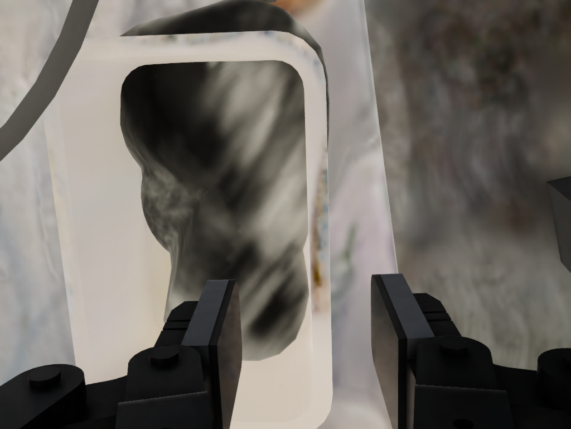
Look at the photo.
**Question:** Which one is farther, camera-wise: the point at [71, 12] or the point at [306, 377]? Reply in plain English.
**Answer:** Probably the point at [306, 377].

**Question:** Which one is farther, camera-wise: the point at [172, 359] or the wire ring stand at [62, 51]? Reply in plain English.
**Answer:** Probably the wire ring stand at [62, 51].

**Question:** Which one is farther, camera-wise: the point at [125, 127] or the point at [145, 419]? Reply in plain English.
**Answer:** Probably the point at [125, 127].

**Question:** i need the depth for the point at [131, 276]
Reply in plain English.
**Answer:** Depth: 255 mm.

